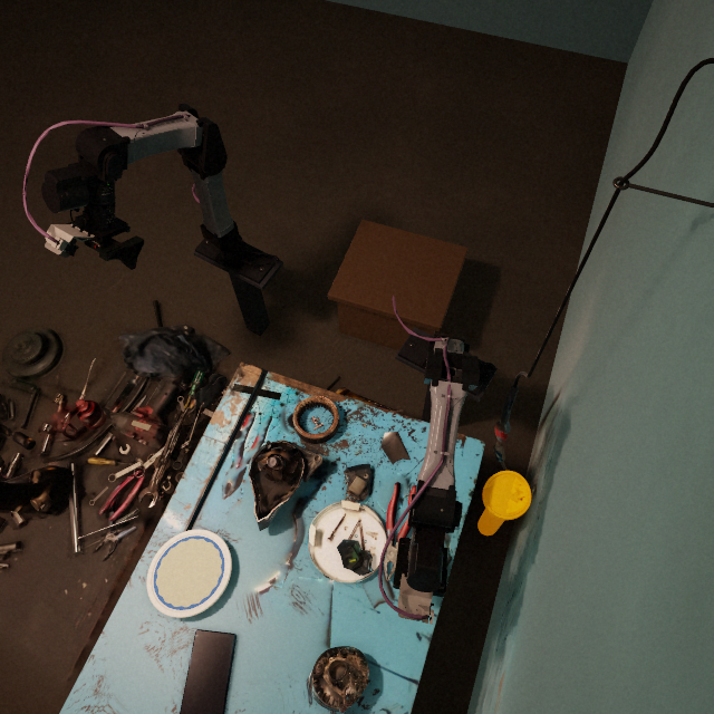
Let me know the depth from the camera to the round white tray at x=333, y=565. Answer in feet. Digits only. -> 4.4
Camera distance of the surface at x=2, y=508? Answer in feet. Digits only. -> 5.7
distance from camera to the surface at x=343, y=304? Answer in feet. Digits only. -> 6.1
